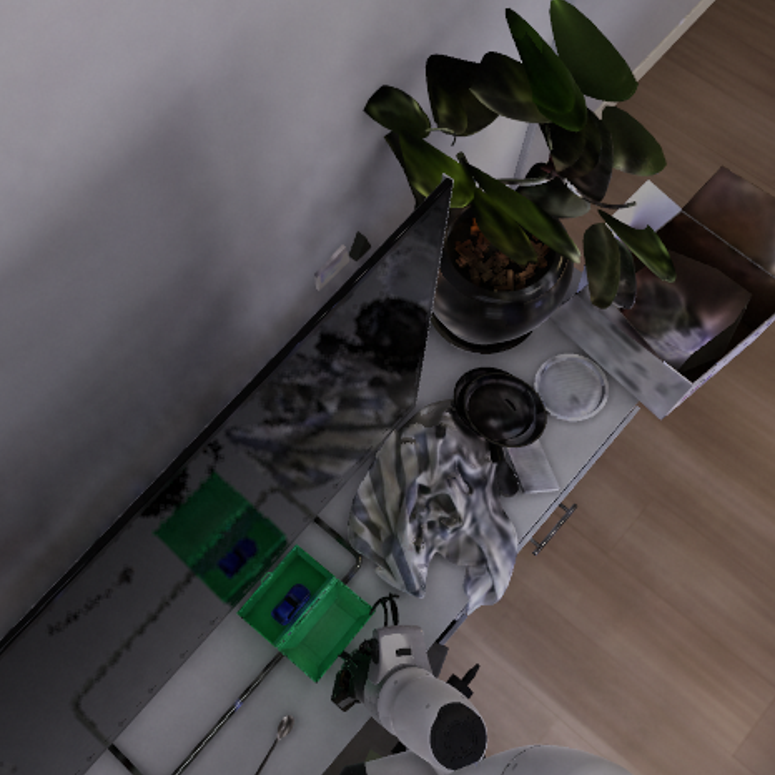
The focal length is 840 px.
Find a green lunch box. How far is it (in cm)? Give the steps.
Pixel: (340, 602)
Endpoints: (276, 646), (334, 576)
Span in the image = sqrt((334 - 276)**2 + (646 - 576)**2) = 91 px
True span ~ 13.4 cm
Distance = focal length * true span / span in the image = 840 * 13.4 / 91 = 123.7 cm
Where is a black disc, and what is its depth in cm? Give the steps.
Pixel: (504, 409)
Endpoints: (472, 369), (527, 445)
Span in the image = sqrt((527 - 472)**2 + (445 - 369)**2) = 94 px
True span ~ 15.7 cm
Distance = focal length * true span / span in the image = 840 * 15.7 / 94 = 140.3 cm
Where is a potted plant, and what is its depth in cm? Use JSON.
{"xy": [523, 276], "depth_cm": 125.2}
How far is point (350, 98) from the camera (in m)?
1.170
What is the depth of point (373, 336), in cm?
92.8
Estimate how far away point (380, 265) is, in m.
0.797
